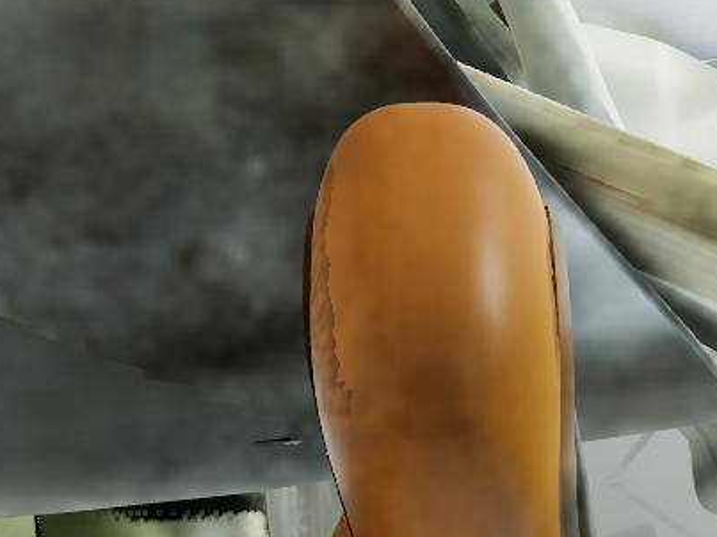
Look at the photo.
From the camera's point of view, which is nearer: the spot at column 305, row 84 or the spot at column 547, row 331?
The spot at column 547, row 331
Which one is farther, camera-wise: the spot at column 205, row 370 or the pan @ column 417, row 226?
The spot at column 205, row 370
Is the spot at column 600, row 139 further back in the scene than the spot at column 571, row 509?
Yes
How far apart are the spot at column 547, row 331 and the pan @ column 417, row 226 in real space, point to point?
1.0 cm
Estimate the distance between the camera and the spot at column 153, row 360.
17.2 cm
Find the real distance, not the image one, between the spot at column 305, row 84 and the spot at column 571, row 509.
3.7 cm
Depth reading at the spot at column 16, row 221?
15.3 cm
